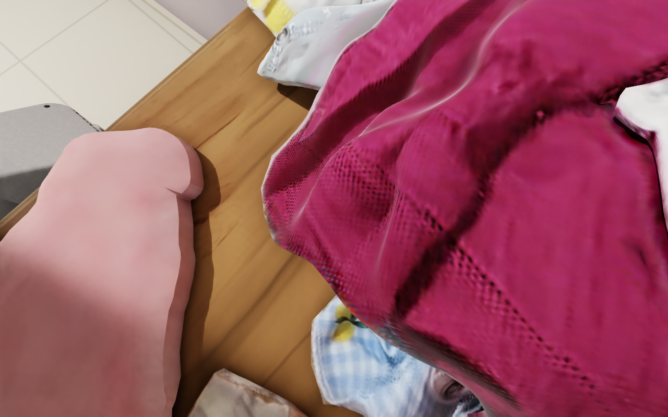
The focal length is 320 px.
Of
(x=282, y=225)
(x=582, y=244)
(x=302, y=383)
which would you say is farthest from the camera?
(x=302, y=383)

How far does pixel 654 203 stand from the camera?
1.85 inches

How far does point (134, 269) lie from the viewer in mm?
120

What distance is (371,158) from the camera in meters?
0.069

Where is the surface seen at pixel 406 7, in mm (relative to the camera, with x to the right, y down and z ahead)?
(24, -65, 103)

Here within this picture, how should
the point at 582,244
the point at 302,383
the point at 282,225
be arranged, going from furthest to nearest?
the point at 302,383
the point at 282,225
the point at 582,244

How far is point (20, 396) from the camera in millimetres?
107

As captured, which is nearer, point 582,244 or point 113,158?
point 582,244

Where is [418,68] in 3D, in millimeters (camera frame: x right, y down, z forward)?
(26, -42, 96)

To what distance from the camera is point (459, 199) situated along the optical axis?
5.4 cm

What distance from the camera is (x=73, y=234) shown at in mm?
122

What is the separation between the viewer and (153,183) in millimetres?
129

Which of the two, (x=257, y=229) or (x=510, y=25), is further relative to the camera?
(x=257, y=229)

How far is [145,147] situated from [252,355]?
0.096 meters

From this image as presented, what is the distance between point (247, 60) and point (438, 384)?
0.167 m

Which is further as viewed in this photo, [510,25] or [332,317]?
[332,317]

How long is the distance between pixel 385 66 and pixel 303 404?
0.128 metres

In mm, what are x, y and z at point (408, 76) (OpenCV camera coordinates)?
(24, -42, 101)

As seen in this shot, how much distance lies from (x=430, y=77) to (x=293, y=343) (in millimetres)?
109

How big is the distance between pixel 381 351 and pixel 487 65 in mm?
106

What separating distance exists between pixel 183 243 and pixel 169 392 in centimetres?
5.4

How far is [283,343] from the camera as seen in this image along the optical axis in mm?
128

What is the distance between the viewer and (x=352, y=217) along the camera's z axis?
0.073 metres
